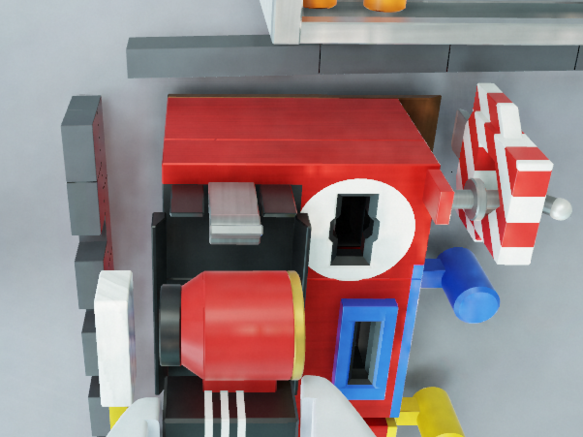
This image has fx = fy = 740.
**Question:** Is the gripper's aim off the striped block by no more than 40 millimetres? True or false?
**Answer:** false

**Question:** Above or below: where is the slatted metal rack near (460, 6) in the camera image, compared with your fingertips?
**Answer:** above

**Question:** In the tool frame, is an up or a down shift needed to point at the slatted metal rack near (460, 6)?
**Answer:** up

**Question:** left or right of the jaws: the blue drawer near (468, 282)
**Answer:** right

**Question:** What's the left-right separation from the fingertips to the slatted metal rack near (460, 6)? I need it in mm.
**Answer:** 42 right

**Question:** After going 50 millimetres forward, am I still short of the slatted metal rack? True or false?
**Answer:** false

